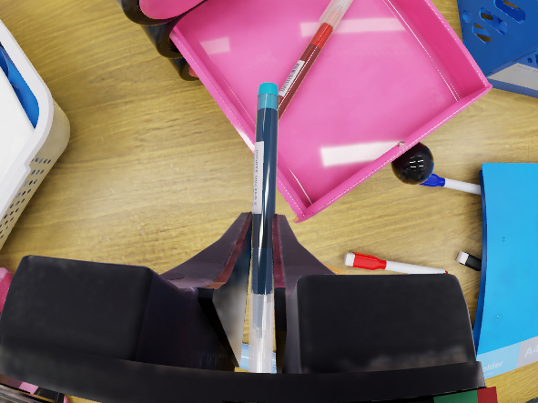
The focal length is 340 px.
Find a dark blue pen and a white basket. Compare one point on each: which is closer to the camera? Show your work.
Dark blue pen: at (262, 125), depth ≈ 14.7 cm
White basket: at (45, 144), depth ≈ 23.9 cm
Compare the depths: 14.7 < 23.9
Closer: dark blue pen
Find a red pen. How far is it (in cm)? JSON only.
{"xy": [286, 89], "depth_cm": 22.6}
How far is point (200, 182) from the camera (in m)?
0.31
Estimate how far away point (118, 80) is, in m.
0.30
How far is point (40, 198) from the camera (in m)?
0.31
